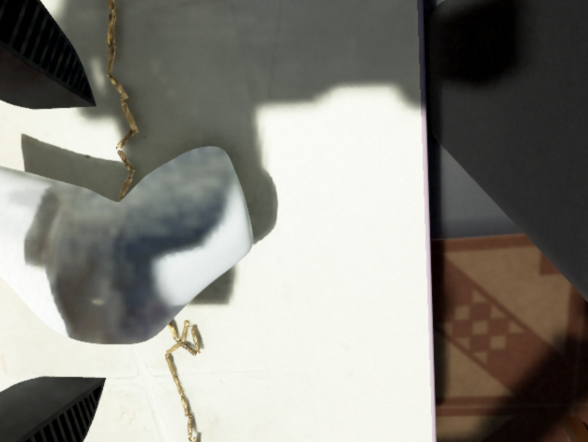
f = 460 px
How far back from the lens is the gold link chain at <127, 113> (centimetres)? Answer: About 20.0 cm.
How far back from the lens is the white cushion at <127, 269> (centimetres)? Answer: About 14.9 cm.
How far back from the lens is the point at <461, 236> (centimetres)? Answer: About 66.3 cm.
How far back from the lens is the point at <144, 198> (centimetres)? Answer: About 16.0 cm.
How far back from the lens is the point at <522, 61> (centimetres)? Answer: About 26.0 cm.
